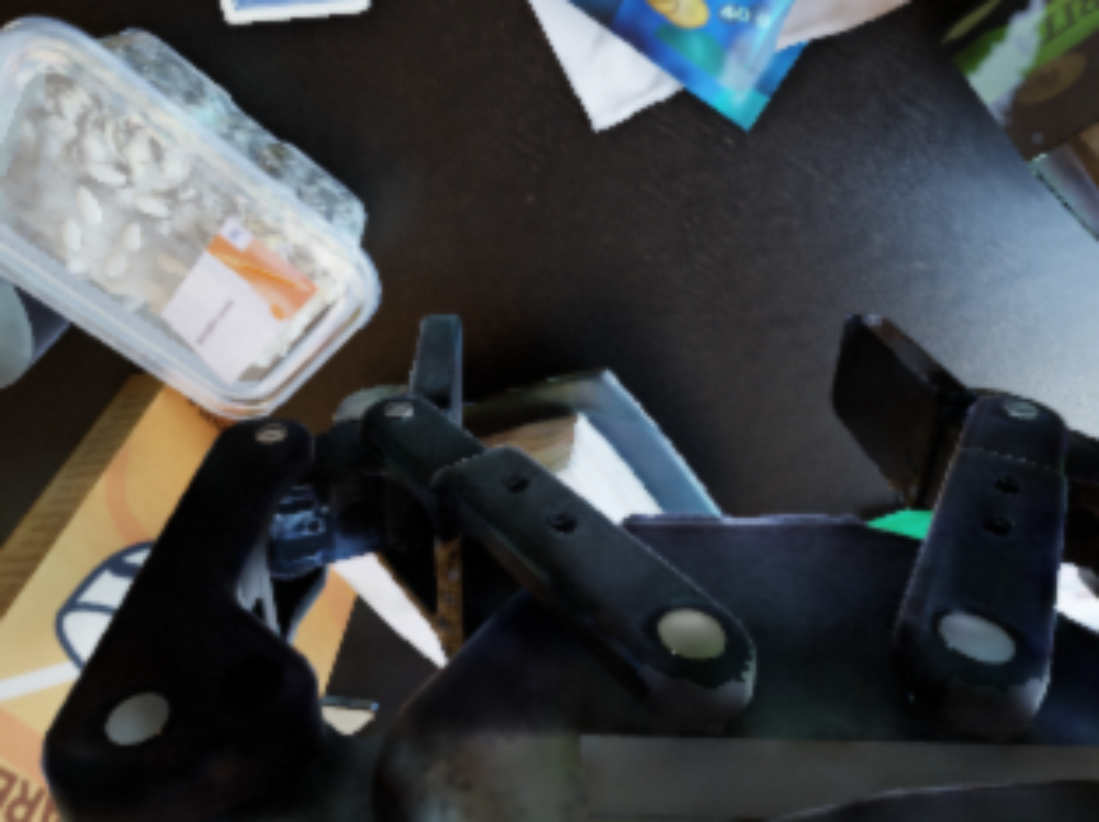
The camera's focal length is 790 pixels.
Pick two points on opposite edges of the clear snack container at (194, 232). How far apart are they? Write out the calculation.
Real size ≈ 13.6 cm
Opposite edges: (84, 328), (231, 101)
Apparent size = √((231 − 84)² + (328 − 101)²) = 270 px
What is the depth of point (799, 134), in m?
0.33
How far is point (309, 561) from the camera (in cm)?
11.6
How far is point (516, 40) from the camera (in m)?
0.33
